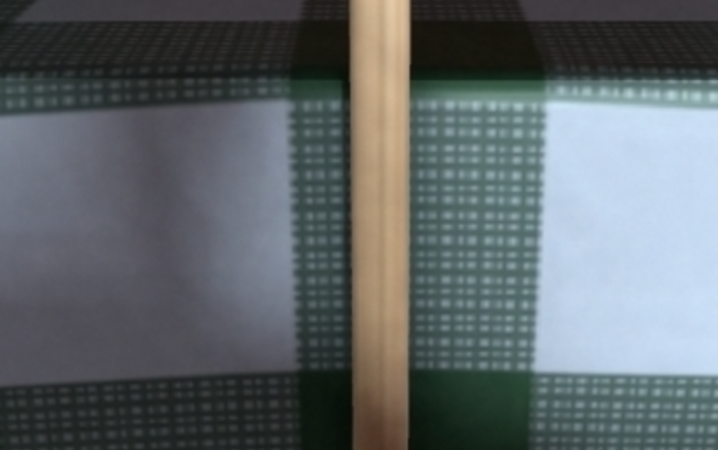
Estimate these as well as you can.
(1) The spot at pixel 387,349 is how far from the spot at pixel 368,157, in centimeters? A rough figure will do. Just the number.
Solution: 2
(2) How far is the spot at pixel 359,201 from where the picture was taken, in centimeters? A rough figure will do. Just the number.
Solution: 17
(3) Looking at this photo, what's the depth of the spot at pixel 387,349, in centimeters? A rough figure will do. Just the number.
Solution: 17
